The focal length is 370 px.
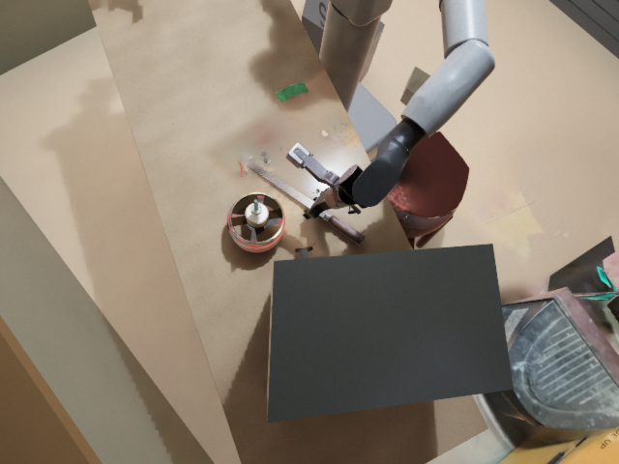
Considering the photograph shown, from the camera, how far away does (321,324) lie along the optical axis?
0.61 metres

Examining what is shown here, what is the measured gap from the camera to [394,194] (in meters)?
1.42

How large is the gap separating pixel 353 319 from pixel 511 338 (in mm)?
1219

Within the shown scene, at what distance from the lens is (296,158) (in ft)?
2.72

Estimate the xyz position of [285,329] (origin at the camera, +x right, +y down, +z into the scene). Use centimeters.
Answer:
(-3.9, 15.9, 60.1)

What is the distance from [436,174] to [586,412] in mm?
1062

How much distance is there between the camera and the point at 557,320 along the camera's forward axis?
4.768ft

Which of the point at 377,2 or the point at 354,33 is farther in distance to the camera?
the point at 354,33

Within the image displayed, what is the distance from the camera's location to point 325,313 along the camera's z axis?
0.61 meters

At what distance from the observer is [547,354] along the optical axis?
4.682ft

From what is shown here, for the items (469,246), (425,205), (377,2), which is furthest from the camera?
(425,205)

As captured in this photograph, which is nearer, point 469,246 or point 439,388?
point 439,388

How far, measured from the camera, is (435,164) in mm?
1482

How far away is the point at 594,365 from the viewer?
1.41 meters

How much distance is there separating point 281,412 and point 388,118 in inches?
59.44

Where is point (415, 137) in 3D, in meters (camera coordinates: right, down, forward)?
(0.215, -0.191, 0.744)

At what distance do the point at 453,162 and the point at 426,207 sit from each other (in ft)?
0.79

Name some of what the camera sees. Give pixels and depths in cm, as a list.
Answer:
- spoked wheel [255,216]: 89.2 cm
- green sandpaper strip [281,97]: 112.8 cm
- flat metal file [291,192]: 102.6 cm
- large dark grey box [344,355]: 59.8 cm
